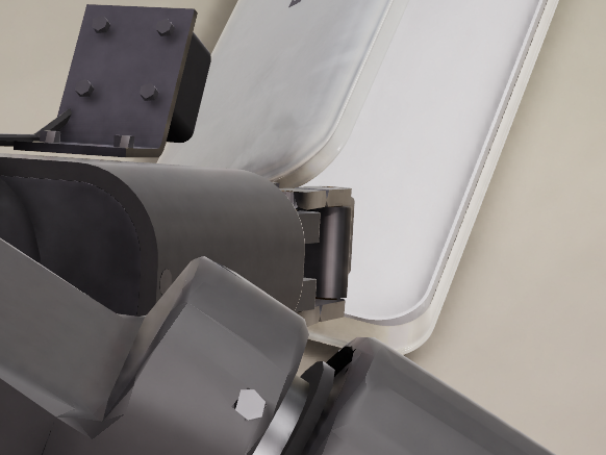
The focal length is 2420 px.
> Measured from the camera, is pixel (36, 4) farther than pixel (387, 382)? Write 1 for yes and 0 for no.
1
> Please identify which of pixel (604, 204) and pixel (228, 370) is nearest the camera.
Out of pixel (604, 204) and pixel (228, 370), closest to the camera is pixel (228, 370).
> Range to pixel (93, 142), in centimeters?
Pixel (93, 142) sits 53.6 cm from the camera.
